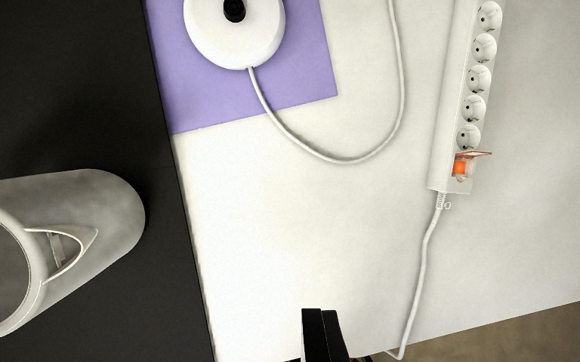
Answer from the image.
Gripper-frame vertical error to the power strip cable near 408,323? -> Down 225 mm.
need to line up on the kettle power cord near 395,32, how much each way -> Right 148 mm, up 251 mm.
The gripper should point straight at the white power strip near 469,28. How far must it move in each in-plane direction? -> Right 244 mm, up 246 mm.
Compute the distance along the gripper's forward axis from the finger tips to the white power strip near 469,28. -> 271 mm.
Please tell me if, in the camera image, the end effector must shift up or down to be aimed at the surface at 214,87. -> Up.
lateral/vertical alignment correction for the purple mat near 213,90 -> Left 119 mm, up 159 mm.
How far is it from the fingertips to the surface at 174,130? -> 329 mm.
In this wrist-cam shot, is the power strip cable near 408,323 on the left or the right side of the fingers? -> Right.
